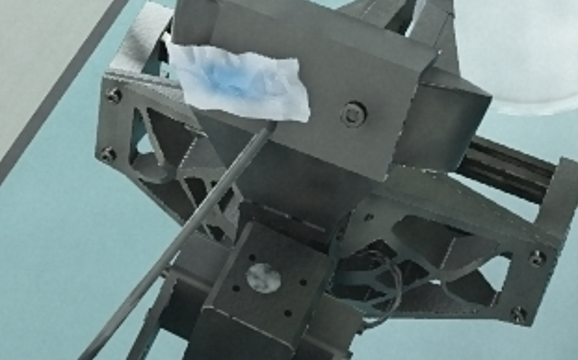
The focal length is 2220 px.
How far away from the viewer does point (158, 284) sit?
965 mm

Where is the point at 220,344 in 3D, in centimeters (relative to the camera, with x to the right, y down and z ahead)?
(-1.9, 4.6, 62.7)

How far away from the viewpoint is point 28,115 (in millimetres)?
1976

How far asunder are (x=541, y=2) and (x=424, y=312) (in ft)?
0.530

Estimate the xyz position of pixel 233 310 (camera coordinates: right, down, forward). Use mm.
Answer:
(-15, 36, 617)

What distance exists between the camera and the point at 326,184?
0.602 metres

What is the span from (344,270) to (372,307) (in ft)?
0.092

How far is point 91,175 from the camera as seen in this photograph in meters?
1.002

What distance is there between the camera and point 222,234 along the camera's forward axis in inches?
27.50

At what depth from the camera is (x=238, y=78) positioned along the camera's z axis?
0.583 meters

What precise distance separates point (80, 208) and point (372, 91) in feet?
1.410

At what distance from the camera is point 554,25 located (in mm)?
802

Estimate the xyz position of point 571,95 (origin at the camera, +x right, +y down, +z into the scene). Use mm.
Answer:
(100, -30, 782)

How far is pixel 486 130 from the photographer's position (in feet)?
3.318

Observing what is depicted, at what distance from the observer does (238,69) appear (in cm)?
58.3
